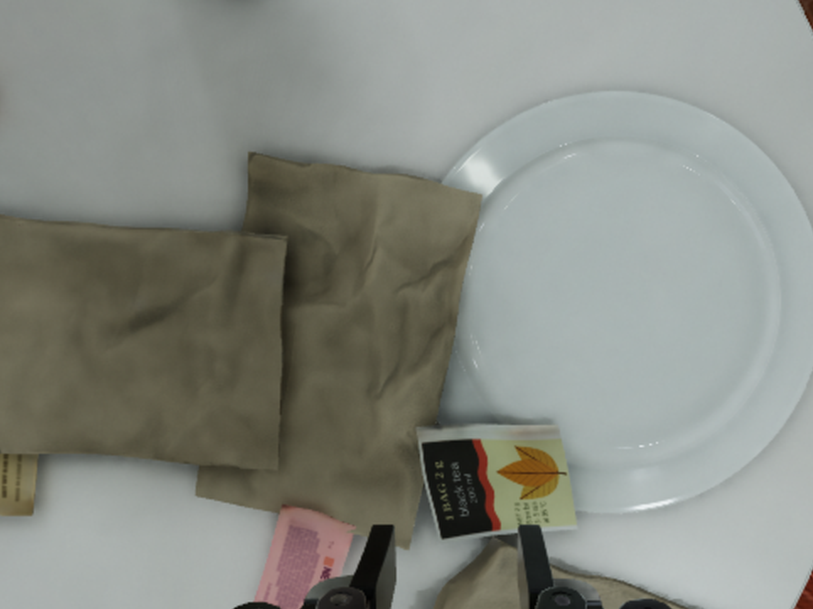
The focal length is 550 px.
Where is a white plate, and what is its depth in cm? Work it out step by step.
Location: (576, 284)
Edges: (628, 512), (634, 91)
Size in the image = sqrt((634 - 628)^2 + (512 - 91)^2) = 421 px
True size ≈ 18.9 cm
Distance = focal length * true size / size in the image = 550 * 18.9 / 421 = 24.7 cm
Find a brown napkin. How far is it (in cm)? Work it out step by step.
Location: (338, 388)
Edges: (299, 507), (366, 172)
Size in the image = sqrt((366 - 299)^2 + (507 - 172)^2) = 342 px
True size ≈ 15.5 cm
Distance = focal length * true size / size in the image = 550 * 15.5 / 342 = 24.9 cm
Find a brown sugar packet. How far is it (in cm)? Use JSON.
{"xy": [0, 490], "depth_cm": 25.2}
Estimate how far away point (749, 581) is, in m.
0.255
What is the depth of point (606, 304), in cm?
23.5
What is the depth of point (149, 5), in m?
0.250
